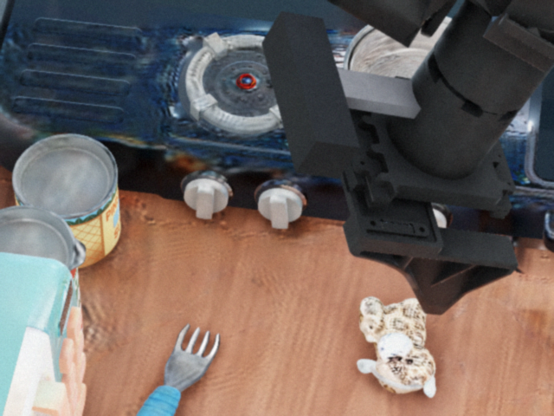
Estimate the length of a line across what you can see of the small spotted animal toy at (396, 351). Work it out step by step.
True size ~ 5.8 cm
Endpoints: (395, 393), (399, 302)
Size in pixels = sqrt((399 - 395)**2 + (393 - 302)**2) = 91 px
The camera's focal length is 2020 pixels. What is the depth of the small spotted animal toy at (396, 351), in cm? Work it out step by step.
Distance = focal length * true size / size in pixels = 2020 * 5.8 / 91 = 128.7 cm
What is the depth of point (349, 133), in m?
1.02
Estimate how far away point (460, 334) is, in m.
1.26
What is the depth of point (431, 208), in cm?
108.6
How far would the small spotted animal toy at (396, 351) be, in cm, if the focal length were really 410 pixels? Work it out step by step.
Distance = focal length * true size / size in pixels = 410 * 5.8 / 91 = 26.1 cm
